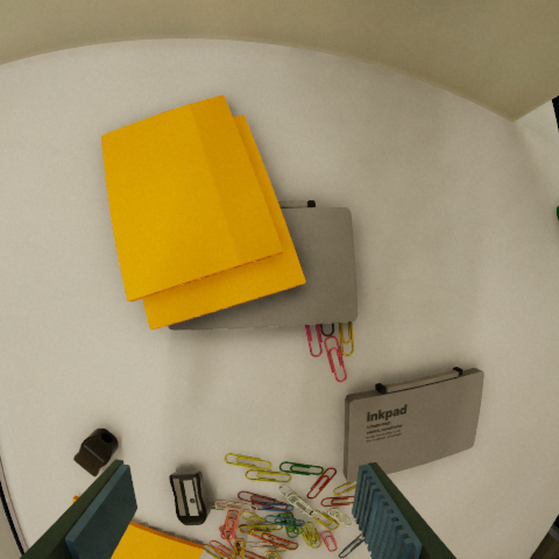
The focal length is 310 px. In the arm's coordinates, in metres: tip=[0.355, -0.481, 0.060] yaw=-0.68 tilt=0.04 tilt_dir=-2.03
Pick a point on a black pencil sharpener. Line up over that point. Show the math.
Black pencil sharpener: at (188, 509)
Spot straight below the gripper: (247, 418)
Gap right in the picture ~ -0.036 m
Gap up in the picture ~ -0.059 m
Picture right, in the arm's axes = (cos(yaw), sin(yaw)) = (cos(-0.68), sin(-0.68)) = (0.778, -0.629)
Picture up, in the arm's axes = (-sin(yaw), cos(yaw)) = (0.629, 0.778)
Move = gap right * picture right + gap up * picture up = -0.036 * (0.778, -0.629) + (-0.059) * (0.629, 0.778) = (-0.065, -0.023) m
Goal = tip + move = (0.355, -0.481) + (-0.065, -0.023) = (0.290, -0.504) m
Distance to move = sqrt((-0.065)**2 + (-0.023)**2) = 0.069 m
Lined up before moving (within 0.02 m)? 0.069 >= 0.02, so no
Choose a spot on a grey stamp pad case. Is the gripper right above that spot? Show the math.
Grey stamp pad case: at (433, 405)
Spot straight below the gripper: (247, 418)
Gap right in the picture ~ 0.112 m
Gap up in the picture ~ 0.003 m
Picture right, in the arm's axes = (cos(yaw), sin(yaw)) = (cos(-0.68), sin(-0.68)) = (0.778, -0.629)
Picture up, in the arm's axes = (-sin(yaw), cos(yaw)) = (0.629, 0.778)
Move = gap right * picture right + gap up * picture up = 0.112 * (0.778, -0.629) + 0.003 * (0.629, 0.778) = (0.089, -0.068) m
Goal = tip + move = (0.355, -0.481) + (0.089, -0.068) = (0.444, -0.549) m
Distance to move = sqrt(0.089**2 + (-0.068)**2) = 0.112 m
Lined up (within 0.02 m)? 0.112 >= 0.02, so no
